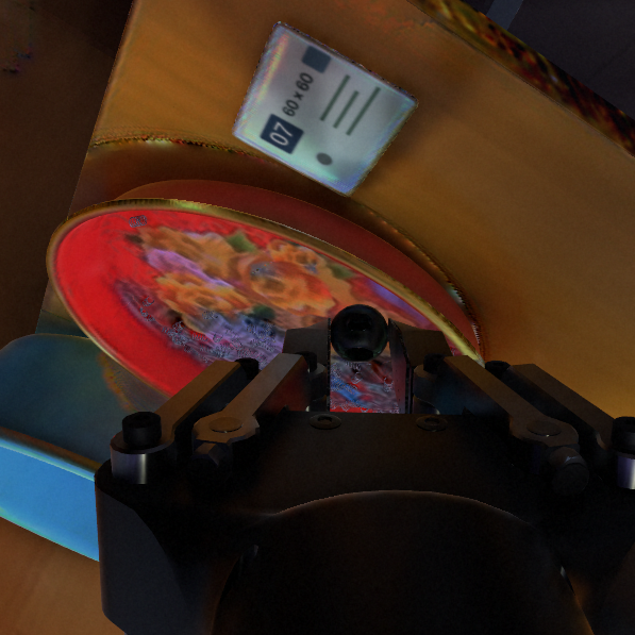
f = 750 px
Need depth of the white label card at (318, 92) from the camera. Answer in mm.
About 241 mm
depth of the spot at pixel (107, 266)
Answer in mm.
About 391 mm
Give the depth of the spot at pixel (124, 226) relative to the camera. Answer in mm.
About 353 mm
please estimate depth for the spot at pixel (608, 517)
Answer in mm.
About 112 mm
Find the depth of the spot at pixel (345, 346). Answer in mm.
About 224 mm
camera to the spot at pixel (322, 132) distance pls
Answer in mm.
About 256 mm
Camera distance of the spot at pixel (353, 162) (mm)?
About 264 mm
